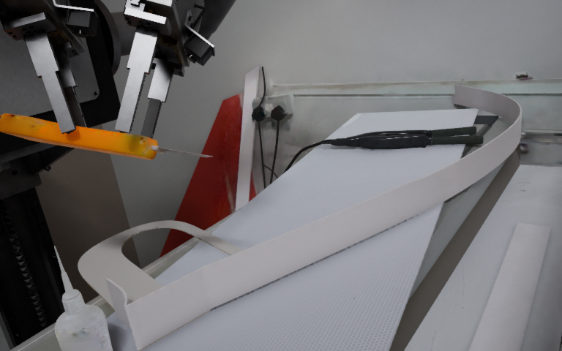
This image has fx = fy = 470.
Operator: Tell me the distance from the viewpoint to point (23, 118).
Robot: 43.1 centimetres.
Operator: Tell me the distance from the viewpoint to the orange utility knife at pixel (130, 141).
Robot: 44.3 centimetres.
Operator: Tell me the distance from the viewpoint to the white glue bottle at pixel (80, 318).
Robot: 41.9 centimetres.
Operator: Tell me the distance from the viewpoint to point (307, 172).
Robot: 88.6 centimetres.
